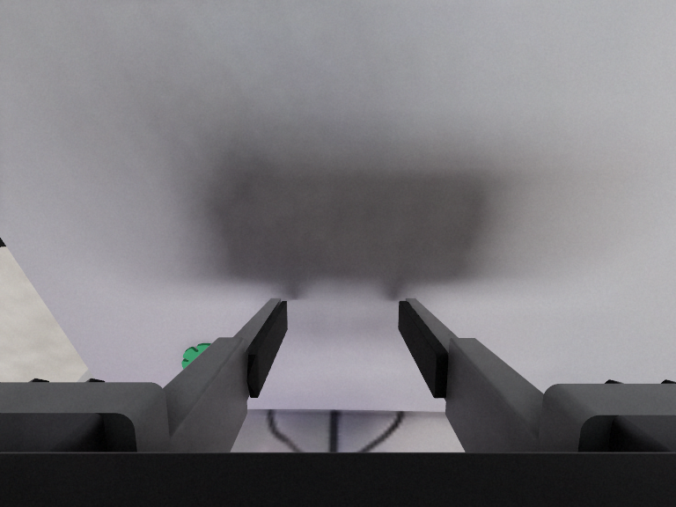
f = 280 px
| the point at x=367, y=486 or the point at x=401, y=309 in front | point at x=367, y=486 |
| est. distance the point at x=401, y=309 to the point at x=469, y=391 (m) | 0.051 |
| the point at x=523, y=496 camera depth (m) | 0.020 |
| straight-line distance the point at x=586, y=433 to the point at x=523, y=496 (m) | 0.020 |
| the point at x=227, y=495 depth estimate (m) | 0.020 |
